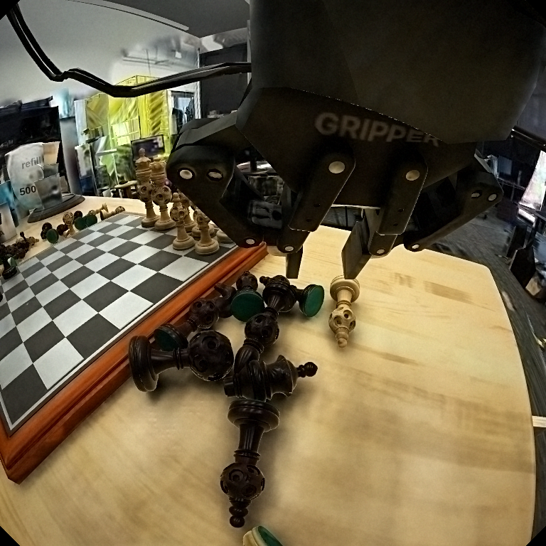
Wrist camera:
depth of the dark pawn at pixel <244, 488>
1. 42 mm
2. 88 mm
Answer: 2
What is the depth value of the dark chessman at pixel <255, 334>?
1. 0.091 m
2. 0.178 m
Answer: 2
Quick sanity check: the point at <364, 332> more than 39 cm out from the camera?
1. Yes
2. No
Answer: 2
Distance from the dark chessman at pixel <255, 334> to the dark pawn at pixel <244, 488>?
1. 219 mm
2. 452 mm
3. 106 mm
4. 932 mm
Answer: 3
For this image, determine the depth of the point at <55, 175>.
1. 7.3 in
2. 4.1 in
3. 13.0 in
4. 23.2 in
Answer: 4
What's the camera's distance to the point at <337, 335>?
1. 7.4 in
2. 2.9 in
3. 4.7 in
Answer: 1
